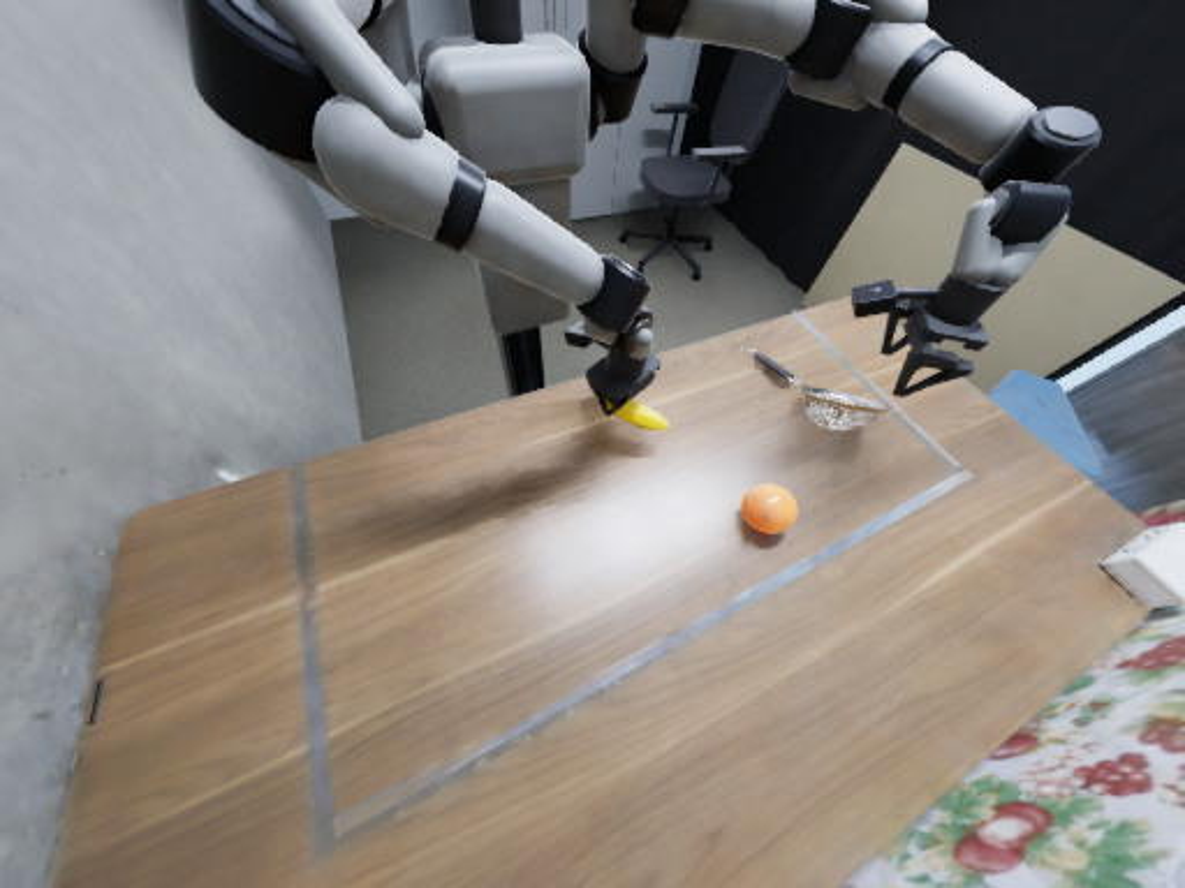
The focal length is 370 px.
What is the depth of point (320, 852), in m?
0.370
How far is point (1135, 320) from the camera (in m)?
1.228
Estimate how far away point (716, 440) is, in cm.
66.3
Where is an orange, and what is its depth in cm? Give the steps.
Pixel: (767, 505)
Edge pixels: (761, 531), (776, 485)
Apparent size = sqrt((776 - 761)**2 + (531 - 485)**2) = 48 px
Physical size ~ 7.1 cm
Distance from the camera = focal length * physical size / apparent size = 370 * 7.1 / 48 = 54.7 cm
